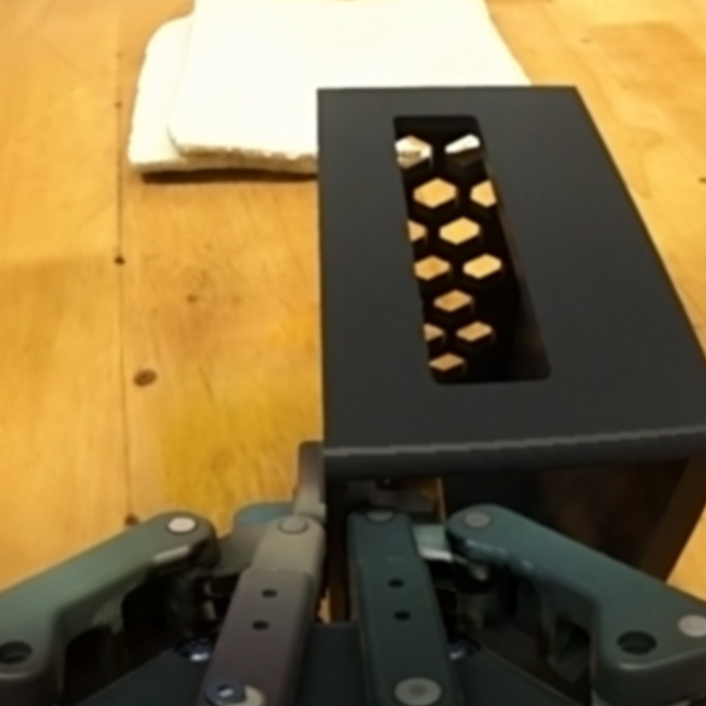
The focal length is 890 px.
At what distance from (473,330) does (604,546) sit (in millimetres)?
171

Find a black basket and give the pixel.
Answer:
[625, 395]

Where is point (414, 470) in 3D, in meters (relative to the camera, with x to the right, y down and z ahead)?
(0.011, 0.021, 0.157)

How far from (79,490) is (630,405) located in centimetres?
22.6

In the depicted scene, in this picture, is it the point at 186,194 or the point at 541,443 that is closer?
the point at 541,443

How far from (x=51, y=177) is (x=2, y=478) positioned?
0.652 feet

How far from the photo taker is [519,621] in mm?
163

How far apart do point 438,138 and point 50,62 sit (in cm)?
39.7

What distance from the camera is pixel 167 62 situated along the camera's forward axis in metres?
0.525

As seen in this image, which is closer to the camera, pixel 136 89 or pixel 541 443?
pixel 541 443

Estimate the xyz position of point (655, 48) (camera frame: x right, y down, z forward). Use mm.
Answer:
(203, -198, 542)

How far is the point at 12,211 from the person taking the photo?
439mm

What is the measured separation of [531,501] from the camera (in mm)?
295

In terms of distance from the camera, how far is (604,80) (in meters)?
0.513

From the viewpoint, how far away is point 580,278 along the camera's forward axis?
18.9 cm

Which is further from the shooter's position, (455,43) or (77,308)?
(455,43)

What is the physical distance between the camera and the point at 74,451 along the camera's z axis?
335mm

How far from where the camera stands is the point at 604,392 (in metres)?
0.165
